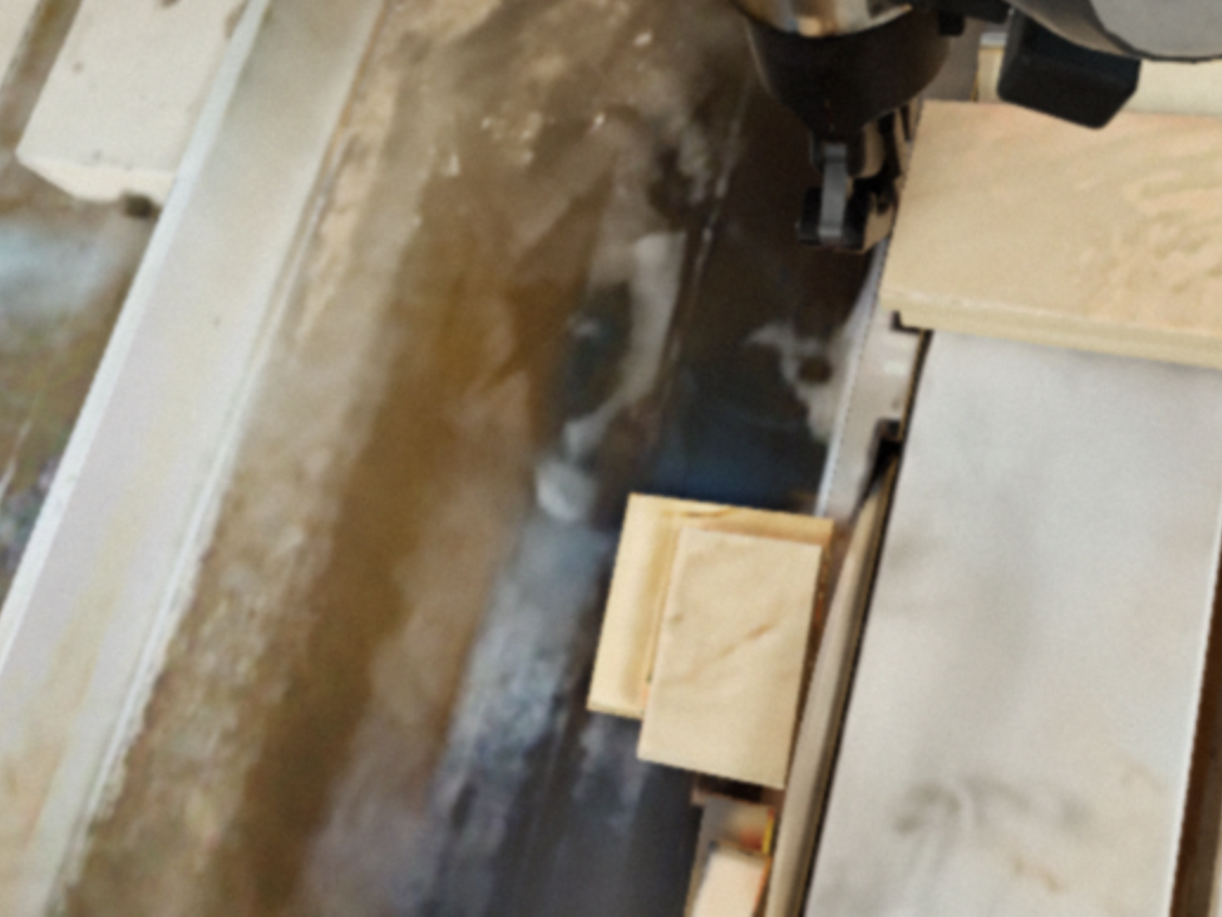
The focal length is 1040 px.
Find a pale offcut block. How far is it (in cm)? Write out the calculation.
Pixel: (756, 617)
Edges: (712, 774), (757, 535)
Size in the image = √((757 − 712)² + (774 − 535)²) = 243 px
True size ≈ 10.0 cm
Depth = focal length × true size / size in the image = 1040 × 10.0 / 243 = 42.8 cm
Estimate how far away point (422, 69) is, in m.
0.620
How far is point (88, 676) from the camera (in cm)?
51.6
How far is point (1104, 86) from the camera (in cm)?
30.2
